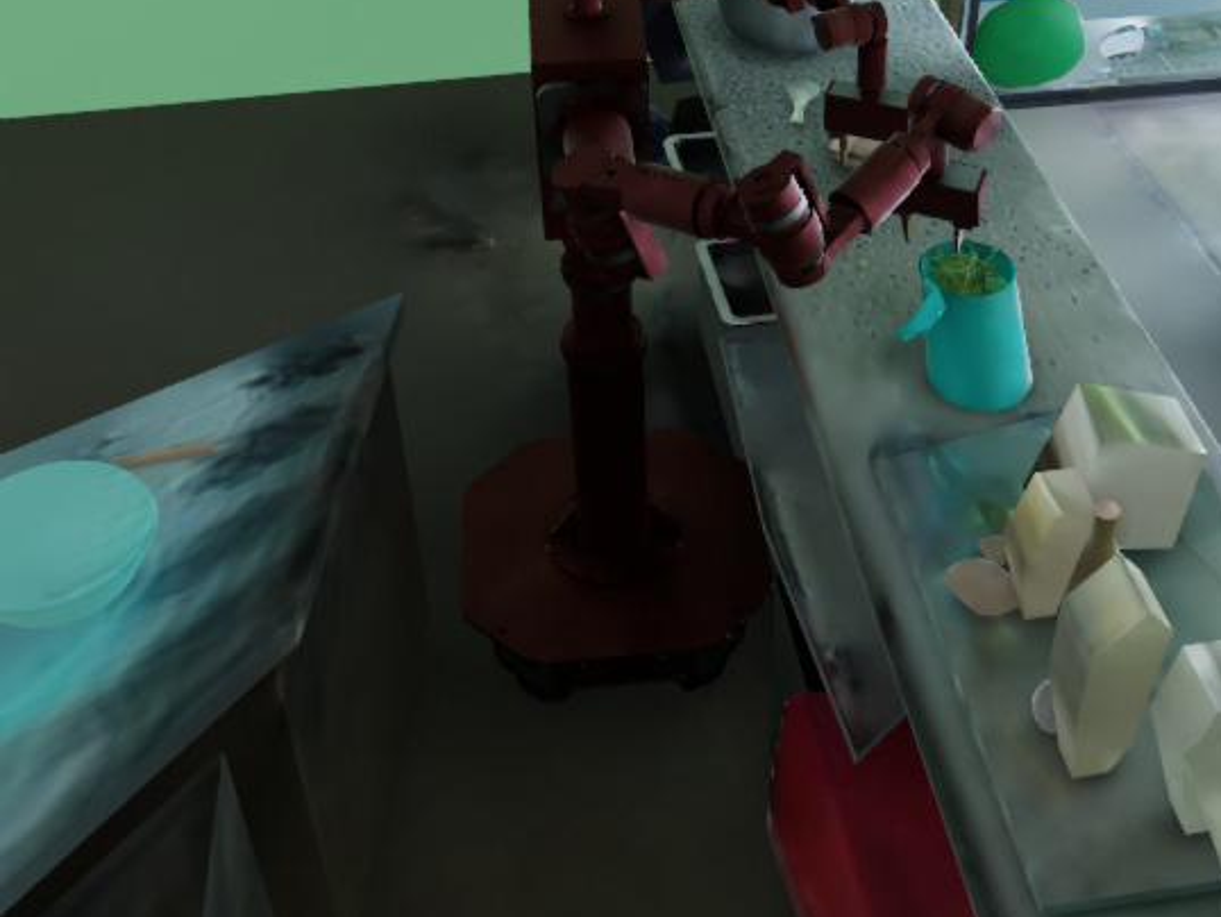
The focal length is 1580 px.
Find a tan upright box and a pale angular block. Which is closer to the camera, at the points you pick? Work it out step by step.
Tan upright box: at (1038, 527), depth ≈ 177.6 cm
Pale angular block: at (1085, 677), depth ≈ 156.3 cm
Depths: 156.3 < 177.6
Answer: pale angular block
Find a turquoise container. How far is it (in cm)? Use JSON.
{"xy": [974, 330], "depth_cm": 219.2}
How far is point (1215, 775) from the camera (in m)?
1.428
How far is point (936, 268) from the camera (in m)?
2.255
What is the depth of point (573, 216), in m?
2.008
